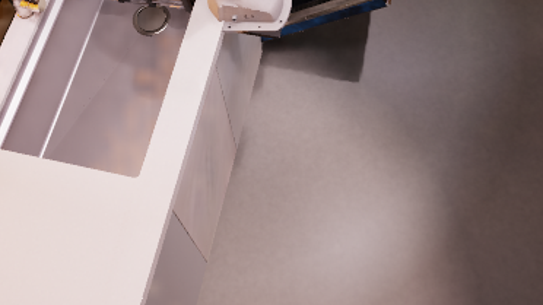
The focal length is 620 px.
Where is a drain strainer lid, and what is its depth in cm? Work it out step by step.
Pixel: (151, 16)
Edges: (137, 19), (166, 19)
Apparent span = 166 - 137 = 29 px
Real span ≈ 9.0 cm
Distance = focal length · real span / apparent span = 620 · 9.0 / 29 = 192.4 cm
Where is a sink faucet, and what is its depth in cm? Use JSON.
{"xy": [27, 10], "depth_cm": 164.1}
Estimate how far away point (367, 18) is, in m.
2.56
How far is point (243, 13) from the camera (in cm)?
156.4
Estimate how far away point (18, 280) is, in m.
1.35
